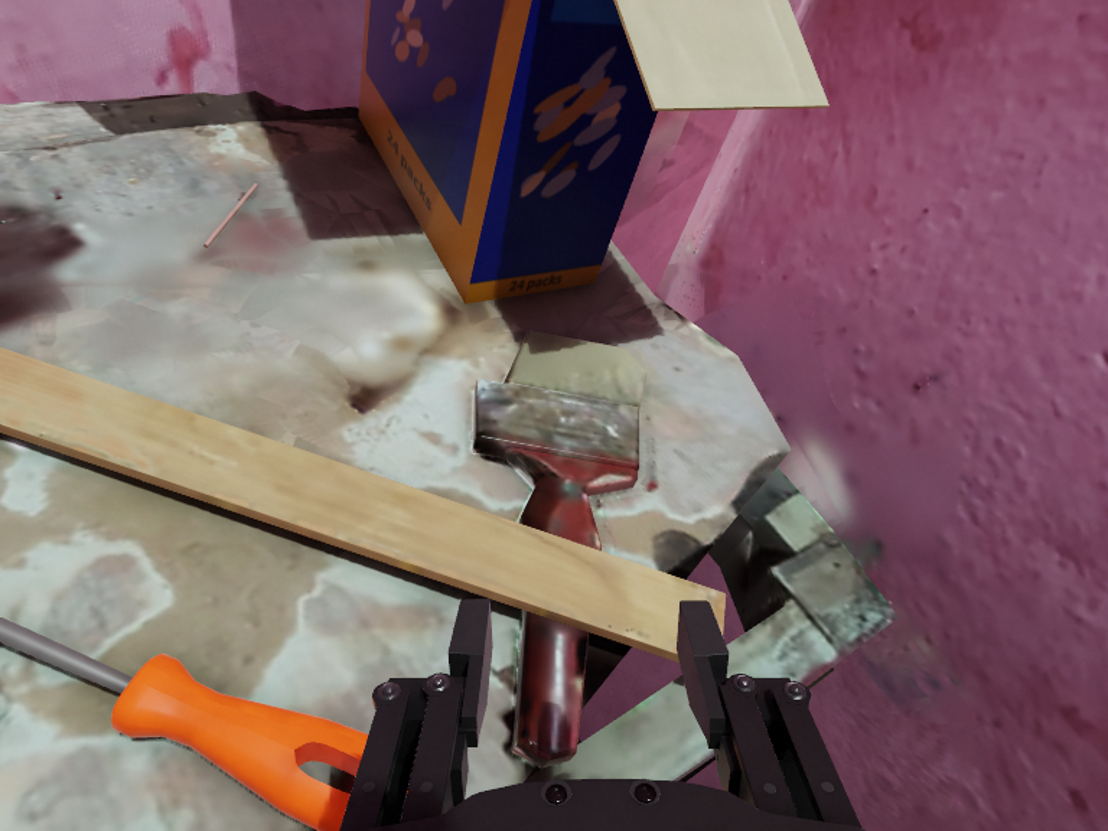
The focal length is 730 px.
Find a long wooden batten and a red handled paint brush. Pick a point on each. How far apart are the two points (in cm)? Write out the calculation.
Long wooden batten: pixel (325, 486), depth ≈ 31.8 cm
Red handled paint brush: pixel (573, 447), depth ≈ 37.4 cm
Difference in the image plane ≈ 11.1 cm
Depth difference = 37.4 − 31.8 = 5.6 cm
Total distance = √(difference in the image plane² + depth difference²) = √(11.1² + 5.6²) = 12.4 cm
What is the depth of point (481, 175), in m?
0.396
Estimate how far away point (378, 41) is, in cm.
49.2
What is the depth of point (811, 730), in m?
0.142
